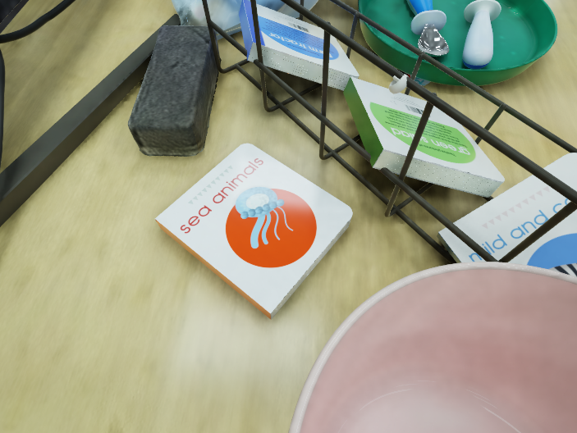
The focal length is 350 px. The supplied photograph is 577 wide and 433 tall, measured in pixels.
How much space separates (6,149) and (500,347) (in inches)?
13.84

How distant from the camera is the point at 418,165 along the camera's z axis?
0.21 meters

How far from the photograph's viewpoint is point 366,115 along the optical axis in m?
0.23

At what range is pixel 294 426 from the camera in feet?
0.25

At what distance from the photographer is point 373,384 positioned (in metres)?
0.15

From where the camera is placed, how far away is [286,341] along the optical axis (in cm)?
20.2

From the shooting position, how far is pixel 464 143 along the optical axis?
245 mm

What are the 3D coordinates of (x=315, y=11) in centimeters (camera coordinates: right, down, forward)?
(2.9, -21.8, 38.2)

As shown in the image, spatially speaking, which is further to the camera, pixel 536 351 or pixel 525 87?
pixel 525 87

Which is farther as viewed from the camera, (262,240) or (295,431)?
(262,240)

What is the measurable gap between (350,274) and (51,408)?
18.4 cm

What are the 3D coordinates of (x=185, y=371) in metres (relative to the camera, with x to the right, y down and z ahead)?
(-0.058, 0.088, 0.193)

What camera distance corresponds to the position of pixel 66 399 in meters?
0.18

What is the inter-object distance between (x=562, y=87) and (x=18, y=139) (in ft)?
1.54

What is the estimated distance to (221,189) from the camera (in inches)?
9.53

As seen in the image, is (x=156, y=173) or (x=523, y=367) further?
(x=156, y=173)

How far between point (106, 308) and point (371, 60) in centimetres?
20.2
